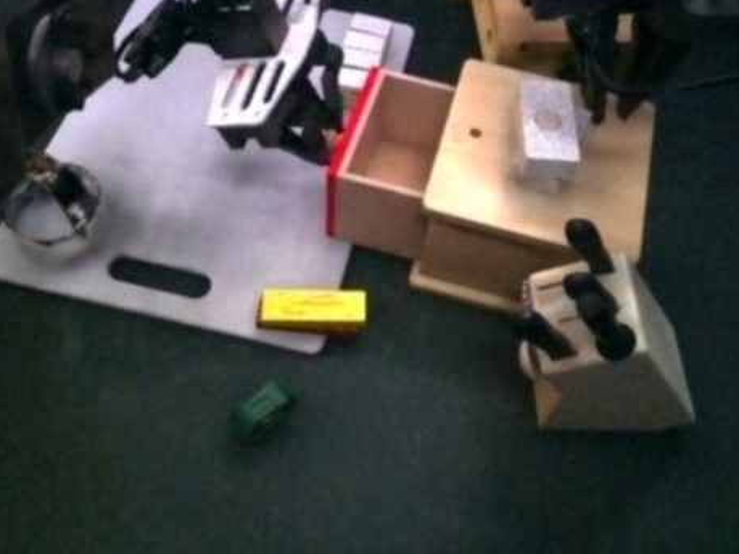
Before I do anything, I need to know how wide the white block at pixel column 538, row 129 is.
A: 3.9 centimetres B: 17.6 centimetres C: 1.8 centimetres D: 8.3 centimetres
A: 3.9 centimetres
